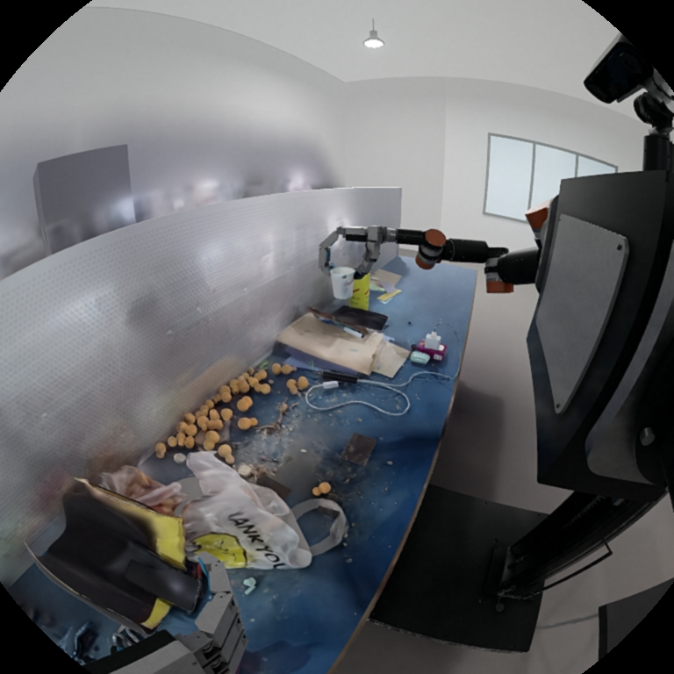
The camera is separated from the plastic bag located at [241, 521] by 415 millimetres.
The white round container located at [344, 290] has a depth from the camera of 796 millimetres.
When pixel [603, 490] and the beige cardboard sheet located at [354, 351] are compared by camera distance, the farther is the beige cardboard sheet located at [354, 351].
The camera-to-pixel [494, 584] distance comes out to 527 millimetres.
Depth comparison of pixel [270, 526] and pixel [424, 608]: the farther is pixel [424, 608].
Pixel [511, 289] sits 781 millimetres from the camera.
